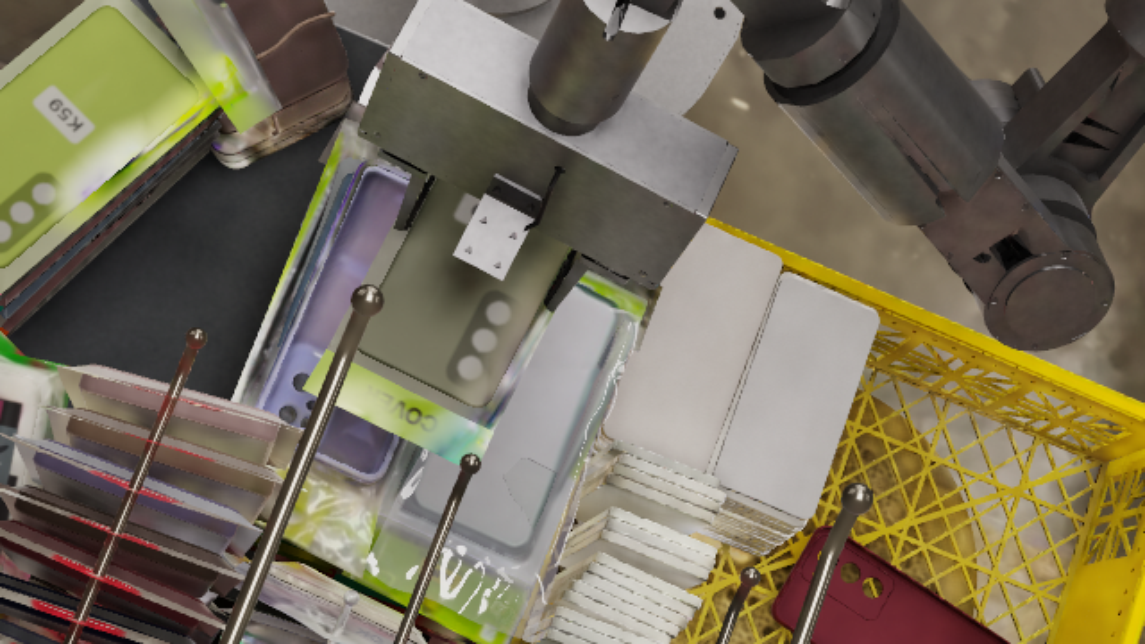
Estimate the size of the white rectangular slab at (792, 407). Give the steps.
Physical span ~ 14.8 cm
Edges: (760, 502), (832, 295)
Span in pixels = sqrt((832 - 760)**2 + (502 - 295)**2) = 219 px
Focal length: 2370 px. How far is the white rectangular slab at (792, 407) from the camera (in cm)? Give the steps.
Distance = focal length * physical span / span in pixels = 2370 * 14.8 / 219 = 160.2 cm
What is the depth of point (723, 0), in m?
2.19
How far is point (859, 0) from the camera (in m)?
1.02
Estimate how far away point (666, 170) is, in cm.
109.1
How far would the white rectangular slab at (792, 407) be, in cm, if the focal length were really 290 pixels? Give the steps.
Distance = focal length * physical span / span in pixels = 290 * 14.8 / 219 = 19.6 cm
